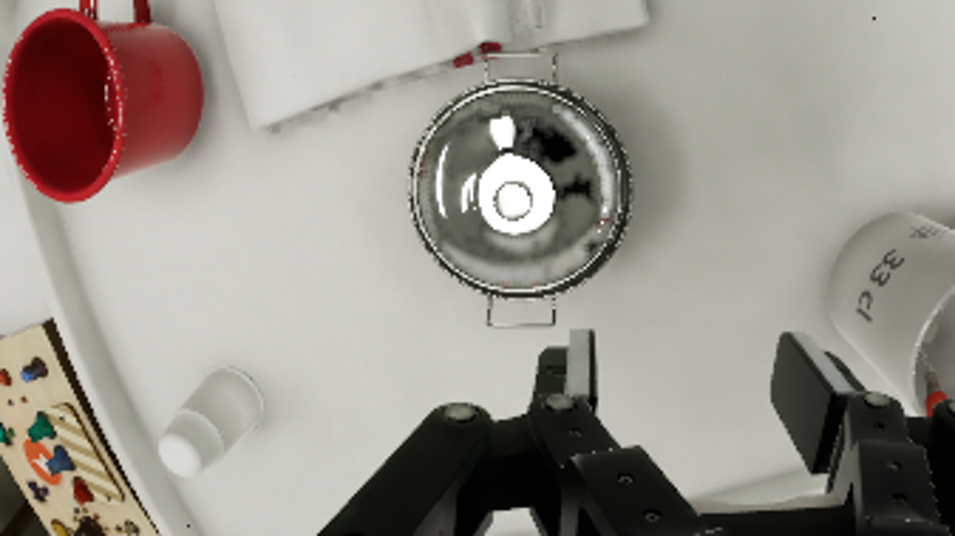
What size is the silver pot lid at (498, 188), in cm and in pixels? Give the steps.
Actual size ~ 9.3 cm
Edge pixels: (413, 188), (626, 188)
Size in pixels = 626 - 413 = 213 px
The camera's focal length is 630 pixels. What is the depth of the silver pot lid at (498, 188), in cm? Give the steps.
Distance from the camera = focal length * actual size / size in pixels = 630 * 9.3 / 213 = 27.5 cm
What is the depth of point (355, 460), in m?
0.341
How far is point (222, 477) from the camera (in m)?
0.348
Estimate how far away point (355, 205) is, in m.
0.312
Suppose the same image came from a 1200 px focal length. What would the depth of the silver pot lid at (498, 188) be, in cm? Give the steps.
Distance from the camera = focal length * actual size / size in pixels = 1200 * 9.3 / 213 = 52.4 cm
